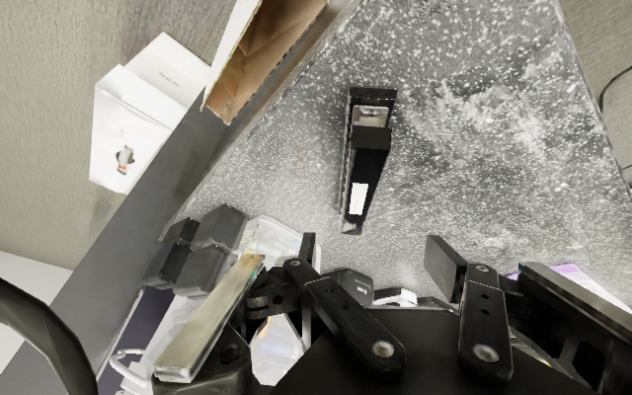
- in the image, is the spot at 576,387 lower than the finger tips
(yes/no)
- Yes.
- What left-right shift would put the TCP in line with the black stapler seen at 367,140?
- The lateral move that lines the hand up with the black stapler seen at 367,140 is 1 mm to the left.
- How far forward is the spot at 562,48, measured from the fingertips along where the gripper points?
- Along where the gripper points, the separation between its tips and the spot at 562,48 is 27 mm.
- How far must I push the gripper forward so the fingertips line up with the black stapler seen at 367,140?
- Moving straight along its axis, the tool tip reaches the level of the black stapler seen at 367,140 after 19 mm.
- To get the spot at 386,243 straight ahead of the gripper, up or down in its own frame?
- To aim directly at the spot at 386,243, the end effector must shift, in its own frame, down.
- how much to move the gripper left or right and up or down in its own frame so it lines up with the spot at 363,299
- The alignment correction needed for the spot at 363,299 in the gripper's own frame is 45 mm to the right and 237 mm down.
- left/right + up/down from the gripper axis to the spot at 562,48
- The sideways and vertical offset from the gripper's axis to the spot at 562,48 is 116 mm to the right and 119 mm up.
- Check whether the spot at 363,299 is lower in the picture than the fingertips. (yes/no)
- Yes.
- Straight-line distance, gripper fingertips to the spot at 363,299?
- The spot at 363,299 is located 355 mm from the end effector's fingertips.
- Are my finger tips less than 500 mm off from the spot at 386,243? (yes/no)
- Yes
